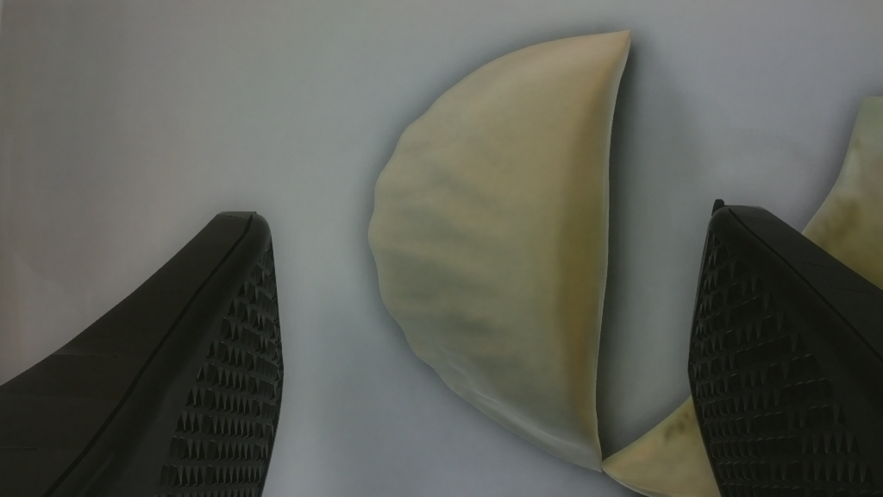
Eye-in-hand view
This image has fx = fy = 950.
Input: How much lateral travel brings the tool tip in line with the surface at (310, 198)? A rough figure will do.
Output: left 0.02 m
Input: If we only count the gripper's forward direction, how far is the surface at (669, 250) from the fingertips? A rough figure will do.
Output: about 0.02 m
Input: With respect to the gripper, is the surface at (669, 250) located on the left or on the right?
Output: right
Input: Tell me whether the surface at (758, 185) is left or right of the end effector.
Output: right
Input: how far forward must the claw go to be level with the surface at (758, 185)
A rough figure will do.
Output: about 0.02 m
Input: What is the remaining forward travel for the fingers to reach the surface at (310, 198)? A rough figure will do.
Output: about 0.02 m
